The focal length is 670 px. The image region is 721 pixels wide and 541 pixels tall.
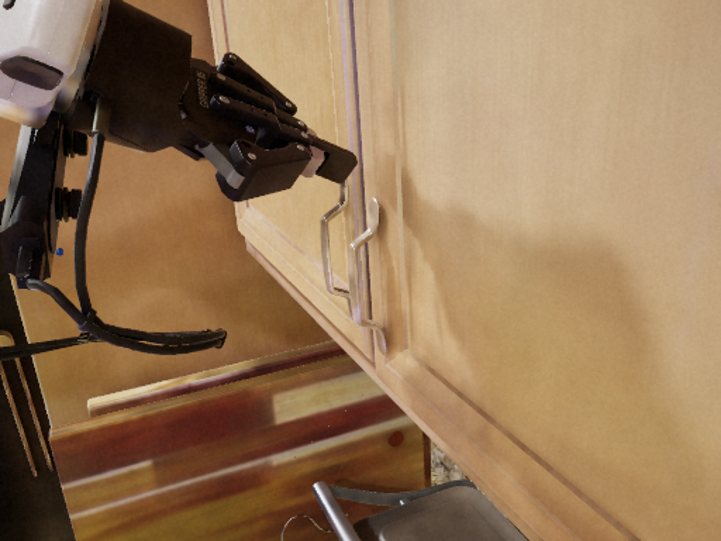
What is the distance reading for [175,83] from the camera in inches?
13.66

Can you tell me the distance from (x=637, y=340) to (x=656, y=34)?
126 millimetres

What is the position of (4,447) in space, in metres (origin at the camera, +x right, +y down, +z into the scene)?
(-0.498, 0.247, 0.935)

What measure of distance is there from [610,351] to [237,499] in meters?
0.752

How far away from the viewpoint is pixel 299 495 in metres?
0.979

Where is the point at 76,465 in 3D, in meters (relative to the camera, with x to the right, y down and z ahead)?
(-0.355, 0.244, 0.836)

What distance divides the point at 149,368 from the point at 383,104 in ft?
2.180

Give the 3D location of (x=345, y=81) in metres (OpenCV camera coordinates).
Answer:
(-0.011, -0.138, 0.486)

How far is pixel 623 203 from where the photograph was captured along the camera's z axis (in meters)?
0.282

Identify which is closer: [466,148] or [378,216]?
[466,148]

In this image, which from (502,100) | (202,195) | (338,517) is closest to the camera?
(502,100)

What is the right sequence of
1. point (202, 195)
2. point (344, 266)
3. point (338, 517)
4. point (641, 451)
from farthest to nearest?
point (202, 195), point (338, 517), point (344, 266), point (641, 451)

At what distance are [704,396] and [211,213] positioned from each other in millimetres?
770

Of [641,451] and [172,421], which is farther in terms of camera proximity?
[172,421]

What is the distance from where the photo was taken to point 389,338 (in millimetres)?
518

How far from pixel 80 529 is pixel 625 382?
79.3 centimetres

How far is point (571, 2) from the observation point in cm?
28.5

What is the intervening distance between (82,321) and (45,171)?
90 millimetres

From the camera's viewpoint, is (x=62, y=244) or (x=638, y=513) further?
(x=62, y=244)

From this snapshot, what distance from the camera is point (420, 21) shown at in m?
0.397

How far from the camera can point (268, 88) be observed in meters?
0.431

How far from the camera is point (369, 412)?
0.982 meters

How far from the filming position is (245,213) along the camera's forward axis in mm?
875
